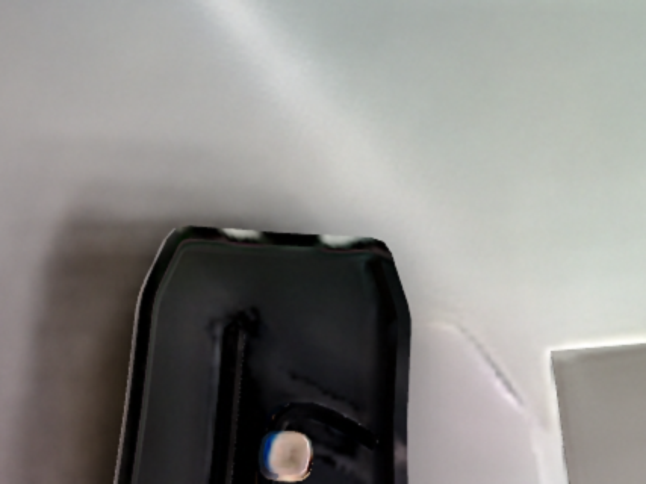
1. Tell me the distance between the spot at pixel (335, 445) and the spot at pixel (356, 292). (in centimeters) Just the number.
2.9
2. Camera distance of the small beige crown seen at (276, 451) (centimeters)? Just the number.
27.3
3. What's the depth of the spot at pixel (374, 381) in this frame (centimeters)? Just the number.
28.3
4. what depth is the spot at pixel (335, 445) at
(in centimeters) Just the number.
28.0
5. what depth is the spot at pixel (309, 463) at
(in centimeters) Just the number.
27.4
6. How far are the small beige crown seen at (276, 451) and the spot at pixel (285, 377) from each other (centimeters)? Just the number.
1.6
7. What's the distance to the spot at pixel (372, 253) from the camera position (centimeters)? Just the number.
28.6
